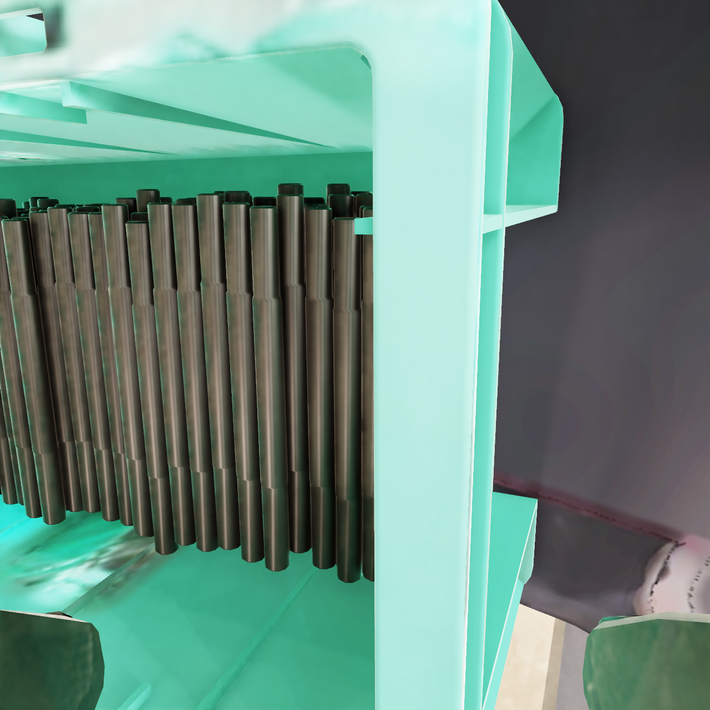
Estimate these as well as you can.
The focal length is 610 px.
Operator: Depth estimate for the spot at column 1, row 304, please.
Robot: 257 mm or so.
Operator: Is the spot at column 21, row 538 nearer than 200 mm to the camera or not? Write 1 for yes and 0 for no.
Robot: 0
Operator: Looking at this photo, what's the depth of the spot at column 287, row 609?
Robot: Maybe 229 mm.
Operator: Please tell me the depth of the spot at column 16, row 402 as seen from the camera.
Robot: Depth: 267 mm.
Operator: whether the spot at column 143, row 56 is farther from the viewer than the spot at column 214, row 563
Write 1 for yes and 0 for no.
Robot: 0
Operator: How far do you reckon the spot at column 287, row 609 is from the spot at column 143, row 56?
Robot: About 191 mm.
